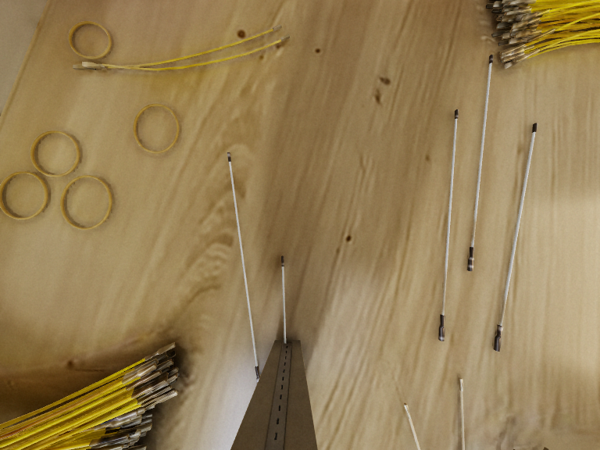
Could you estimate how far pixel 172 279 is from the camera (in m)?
0.099

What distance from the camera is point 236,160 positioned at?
0.105 metres

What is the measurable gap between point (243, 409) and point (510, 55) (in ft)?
0.844

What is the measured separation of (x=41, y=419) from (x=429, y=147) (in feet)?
0.738

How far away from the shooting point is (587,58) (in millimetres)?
110

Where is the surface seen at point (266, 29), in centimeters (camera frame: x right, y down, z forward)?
(-2.1, -12.5, 11.2)

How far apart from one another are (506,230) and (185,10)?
0.788 feet

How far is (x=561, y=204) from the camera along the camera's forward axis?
10.2cm

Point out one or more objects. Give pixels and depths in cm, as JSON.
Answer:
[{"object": "thin white rod", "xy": [442, 328], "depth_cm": 9.4}, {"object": "yellow rubber band", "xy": [45, 192], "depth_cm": 10.1}]

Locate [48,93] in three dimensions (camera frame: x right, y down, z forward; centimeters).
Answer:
(-15.6, -8.2, 10.8)

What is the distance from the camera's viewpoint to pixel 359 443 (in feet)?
0.300

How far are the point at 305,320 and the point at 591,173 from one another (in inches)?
7.45

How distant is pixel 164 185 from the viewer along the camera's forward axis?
0.339 ft

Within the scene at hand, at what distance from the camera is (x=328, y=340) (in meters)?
0.096

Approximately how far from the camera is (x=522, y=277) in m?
0.099
